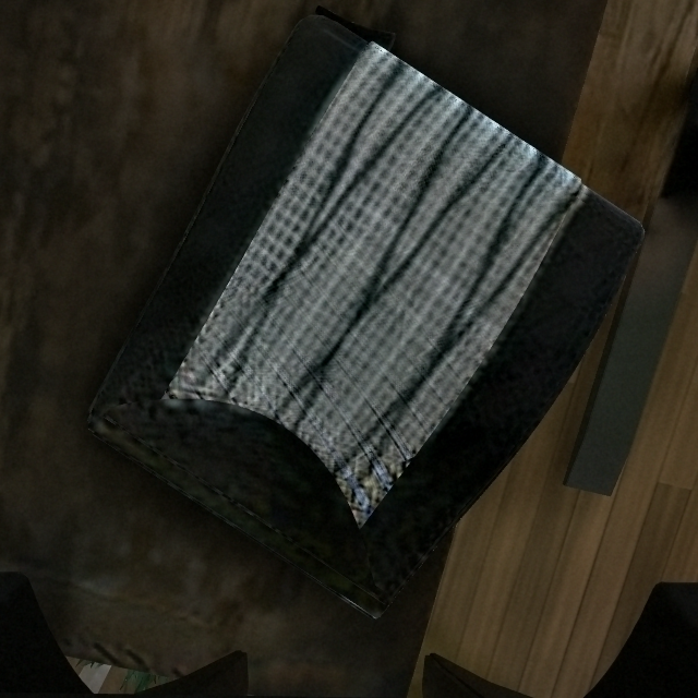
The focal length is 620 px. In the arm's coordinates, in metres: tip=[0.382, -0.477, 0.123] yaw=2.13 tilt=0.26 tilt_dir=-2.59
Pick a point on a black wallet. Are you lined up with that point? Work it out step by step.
Black wallet: at (283, 390)
Going straight down, the gripper lands at: (336, 607)
Offset right in the image ≈ -0.014 m
Offset up in the image ≈ 0.068 m
Image right, in the arm's axes = (cos(yaw), sin(yaw)) = (cos(2.13), sin(2.13)) = (-0.531, 0.848)
Image up, in the arm's axes = (-sin(yaw), cos(yaw)) = (-0.848, -0.531)
Move = offset right × image right + offset up × image up = -0.014 × (-0.531, 0.848) + 0.068 × (-0.848, -0.531) = (-0.050, -0.048) m
New position = tip + move = (0.382, -0.477) + (-0.050, -0.048) = (0.332, -0.525) m
Distance to move = √((-0.050)² + (-0.048)²) = 0.069 m
Lined up (within 0.02 m)? 0.069 ≥ 0.02, so no
